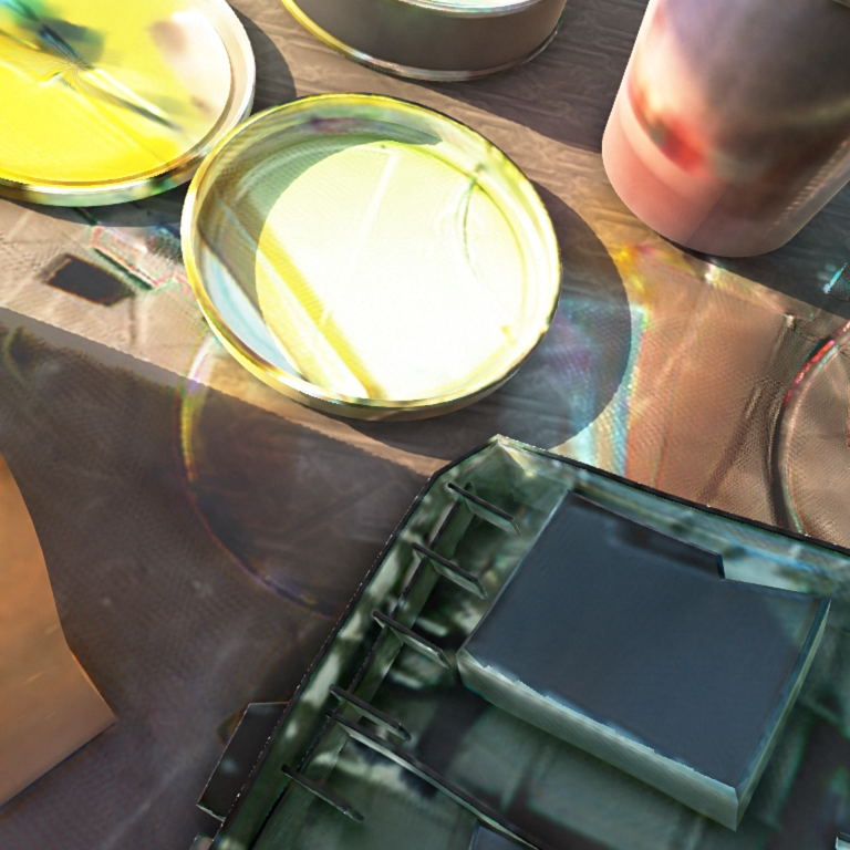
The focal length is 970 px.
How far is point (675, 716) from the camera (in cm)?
22.0
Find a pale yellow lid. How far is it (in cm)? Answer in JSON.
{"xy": [373, 210], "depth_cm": 35.8}
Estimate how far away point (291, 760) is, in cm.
25.0
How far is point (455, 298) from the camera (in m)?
0.347
